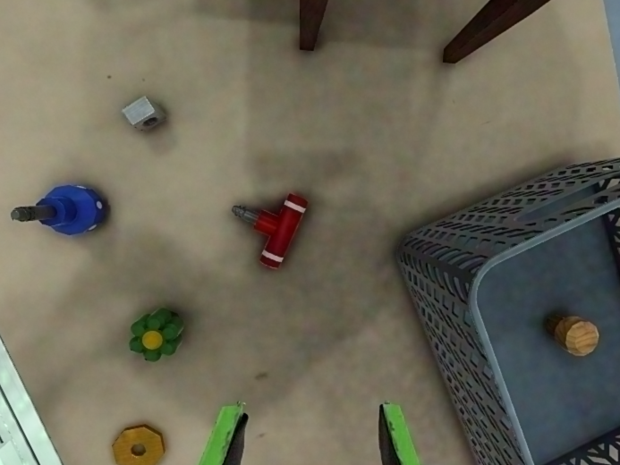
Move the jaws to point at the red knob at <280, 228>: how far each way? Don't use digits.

left by three centimetres, then up by six centimetres

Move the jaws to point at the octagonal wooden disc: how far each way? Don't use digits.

left by seventeen centimetres, then down by fourteen centimetres

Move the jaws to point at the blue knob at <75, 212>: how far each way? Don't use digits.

left by eighteen centimetres, then up by eight centimetres

